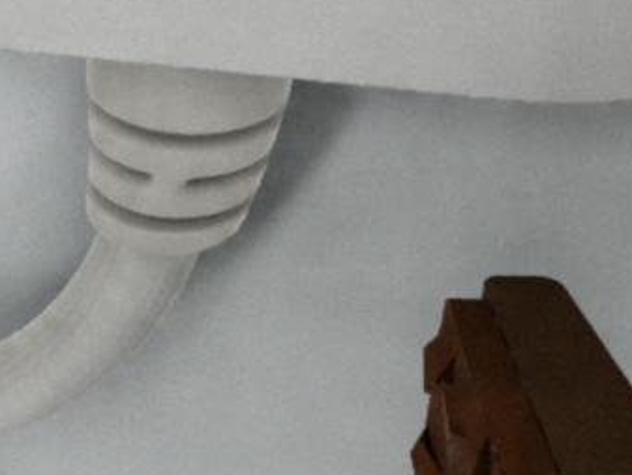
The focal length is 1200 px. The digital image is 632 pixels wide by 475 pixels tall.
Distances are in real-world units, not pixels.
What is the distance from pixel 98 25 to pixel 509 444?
2.7 cm

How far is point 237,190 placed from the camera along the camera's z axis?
0.242ft

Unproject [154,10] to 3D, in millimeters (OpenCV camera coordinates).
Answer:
(-7, -10, 54)

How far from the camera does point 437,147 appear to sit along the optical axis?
9.4cm

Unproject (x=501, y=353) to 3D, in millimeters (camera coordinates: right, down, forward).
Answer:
(9, 6, 61)

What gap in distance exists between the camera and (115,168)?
0.241ft

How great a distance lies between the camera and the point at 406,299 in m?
0.103

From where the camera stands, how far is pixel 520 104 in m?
0.092

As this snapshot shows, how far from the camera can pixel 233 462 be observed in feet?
0.382

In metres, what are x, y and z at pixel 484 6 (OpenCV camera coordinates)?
(0.007, -0.010, 0.053)

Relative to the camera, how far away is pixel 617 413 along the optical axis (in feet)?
0.187

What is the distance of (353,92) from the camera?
9.2 centimetres

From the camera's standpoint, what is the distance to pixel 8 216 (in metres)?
0.101
